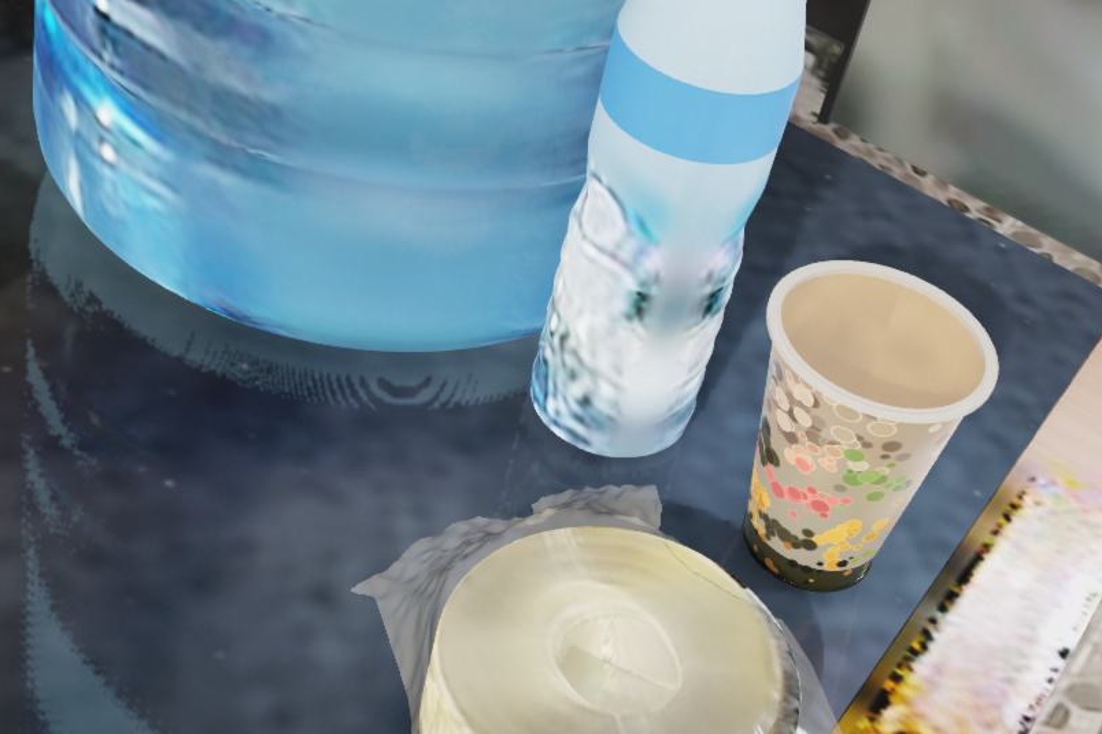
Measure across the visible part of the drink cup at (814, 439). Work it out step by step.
Physical size: about 11.3 cm
Opposite edges: (744, 541), (924, 280)
Size in the image = sqrt((924 - 744)^2 + (541 - 280)^2) = 317 px
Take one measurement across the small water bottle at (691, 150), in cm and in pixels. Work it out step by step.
Physical size: about 6.1 cm
Opposite edges: (593, 120), (768, 174)
Size in the image = sqrt((768 - 593)^2 + (174 - 120)^2) = 183 px
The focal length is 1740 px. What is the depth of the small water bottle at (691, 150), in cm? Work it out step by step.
Distance = focal length * physical size / size in the image = 1740 * 6.1 / 183 = 58.0 cm
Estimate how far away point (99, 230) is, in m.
0.628
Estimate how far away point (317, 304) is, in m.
0.609
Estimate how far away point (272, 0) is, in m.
0.542
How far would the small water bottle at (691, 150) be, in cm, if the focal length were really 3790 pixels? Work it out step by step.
Distance = focal length * physical size / size in the image = 3790 * 6.1 / 183 = 126.3 cm
